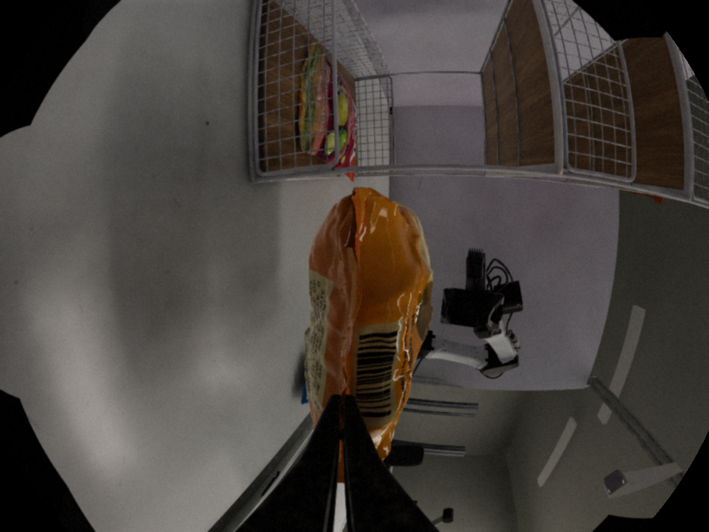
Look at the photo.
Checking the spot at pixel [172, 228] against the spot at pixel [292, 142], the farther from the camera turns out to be the spot at pixel [292, 142].
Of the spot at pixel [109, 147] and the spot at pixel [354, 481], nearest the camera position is the spot at pixel [354, 481].
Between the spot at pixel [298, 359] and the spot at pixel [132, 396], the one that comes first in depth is the spot at pixel [132, 396].
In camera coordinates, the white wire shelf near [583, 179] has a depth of 13.6 cm.
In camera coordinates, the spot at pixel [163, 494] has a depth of 10.4 cm.
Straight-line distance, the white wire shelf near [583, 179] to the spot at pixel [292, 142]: 25.6 cm.
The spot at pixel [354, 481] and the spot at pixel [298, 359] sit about 28.8 cm from each other.
